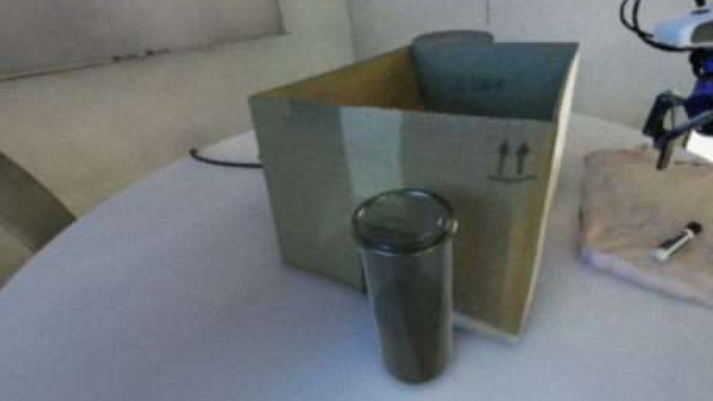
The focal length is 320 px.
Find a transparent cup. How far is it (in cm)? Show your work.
Position in the image: (420, 304)
Edges: (373, 317), (450, 310)
Size in the image = √((450 − 373)² + (317 − 310)²) = 77 px
Physical size ≈ 7.4 cm
Distance = focal length × physical size ÷ size in the image = 320 × 7.4 ÷ 77 = 30.8 cm
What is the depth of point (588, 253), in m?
0.46
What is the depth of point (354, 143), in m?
0.36
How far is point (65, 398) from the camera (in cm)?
36.0
